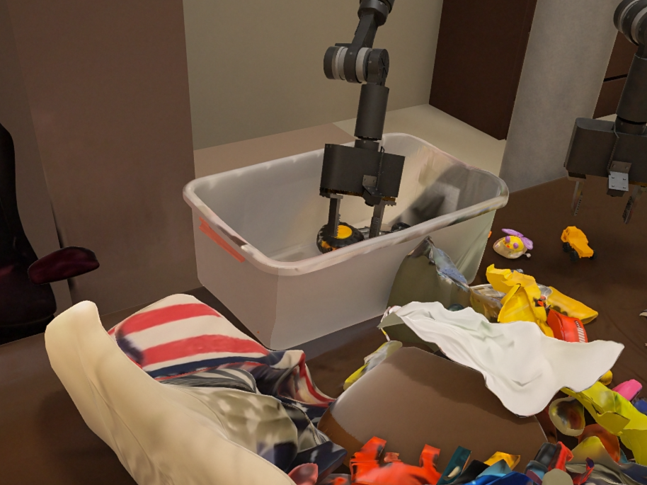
The z-distance from the camera to the cream fabric at (241, 442) is 58.8 centimetres.
Looking through the camera, the white cloth at (536, 357) is about 75.0 centimetres away.
The point at (369, 284) and the cream fabric at (241, 442) are 38.0 centimetres apart.
Of the point at (393, 227) and the point at (203, 200), the camera is closer to the point at (203, 200).
